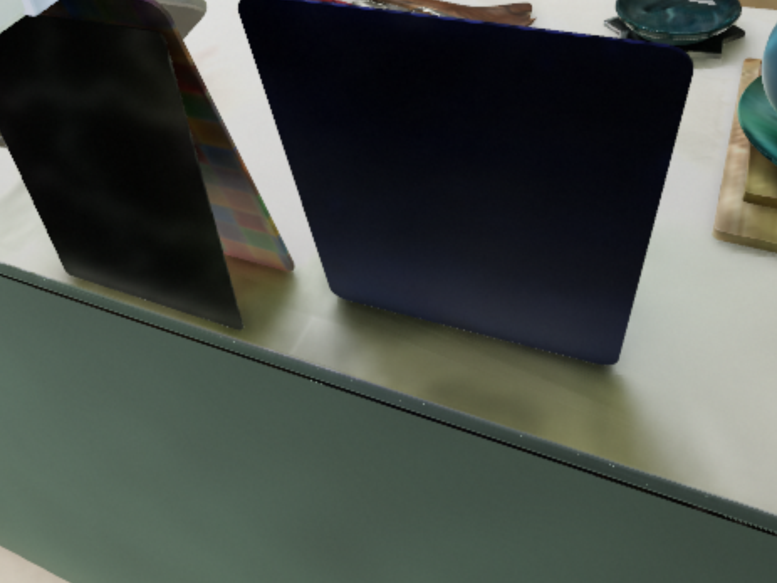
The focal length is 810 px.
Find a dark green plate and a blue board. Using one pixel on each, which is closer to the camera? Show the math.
Dark green plate: pixel (692, 0), depth ≈ 93.2 cm
Blue board: pixel (519, 199), depth ≈ 47.7 cm
Comparison: 47.7 < 93.2
Closer to the camera: blue board
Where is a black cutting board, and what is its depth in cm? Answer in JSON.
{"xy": [93, 158], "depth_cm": 60.1}
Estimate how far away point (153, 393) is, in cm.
79.8
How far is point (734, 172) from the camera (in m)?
0.714
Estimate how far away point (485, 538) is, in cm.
67.4
